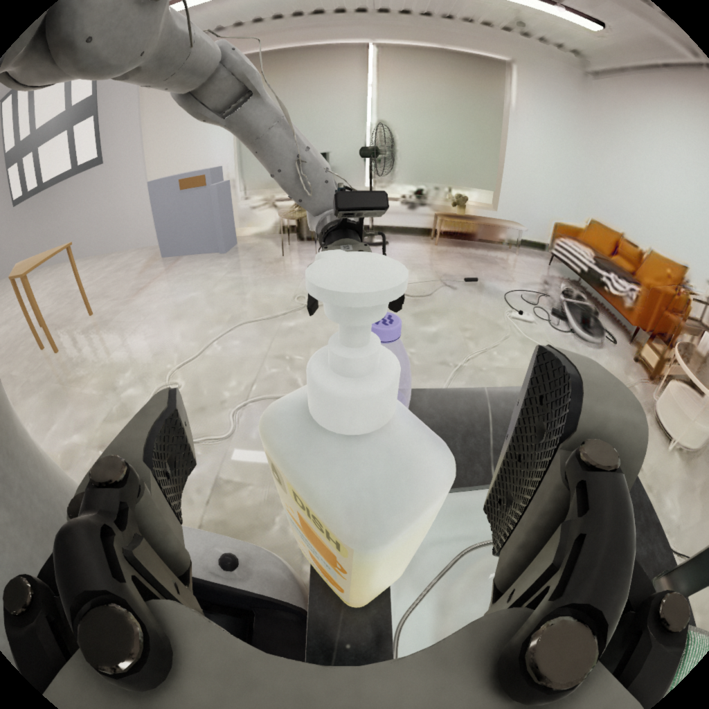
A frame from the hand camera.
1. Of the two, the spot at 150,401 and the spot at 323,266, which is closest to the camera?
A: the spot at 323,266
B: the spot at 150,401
B
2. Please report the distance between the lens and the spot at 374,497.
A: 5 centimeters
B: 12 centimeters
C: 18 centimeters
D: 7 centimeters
B
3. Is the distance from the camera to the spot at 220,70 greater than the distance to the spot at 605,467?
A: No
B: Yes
B
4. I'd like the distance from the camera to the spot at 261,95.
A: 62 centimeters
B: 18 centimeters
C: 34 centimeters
C
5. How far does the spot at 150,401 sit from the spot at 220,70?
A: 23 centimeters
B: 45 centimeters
B
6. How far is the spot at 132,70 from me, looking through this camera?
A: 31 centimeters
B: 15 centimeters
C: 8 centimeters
B
